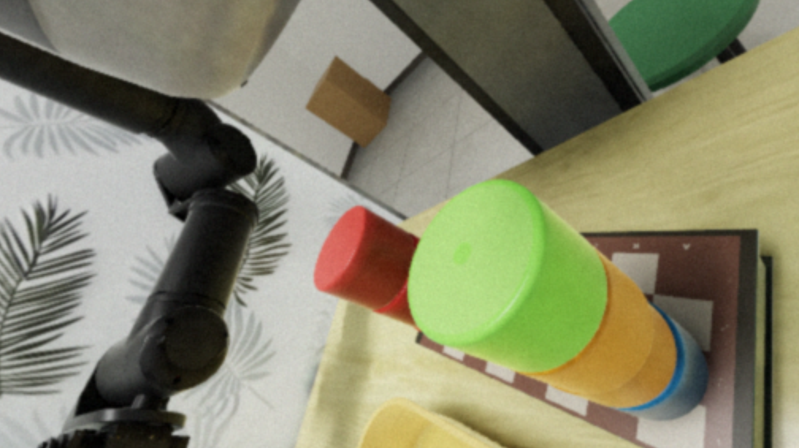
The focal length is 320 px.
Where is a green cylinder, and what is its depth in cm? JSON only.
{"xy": [523, 258], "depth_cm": 8.1}
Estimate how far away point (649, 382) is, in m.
0.126
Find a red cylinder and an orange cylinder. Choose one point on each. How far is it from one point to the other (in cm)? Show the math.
Red cylinder: pixel (367, 250), depth ≈ 16.9 cm
Orange cylinder: pixel (611, 369), depth ≈ 10.6 cm
Gap across the image ≈ 9.6 cm
Depth gap = 16.9 - 10.6 = 6.3 cm
Total distance = √(gap across the image² + depth gap²) = √(9.6² + 6.3²) = 11.5 cm
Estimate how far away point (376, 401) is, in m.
0.388
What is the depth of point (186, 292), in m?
0.336
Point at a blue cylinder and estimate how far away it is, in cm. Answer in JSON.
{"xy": [672, 404], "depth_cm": 14.0}
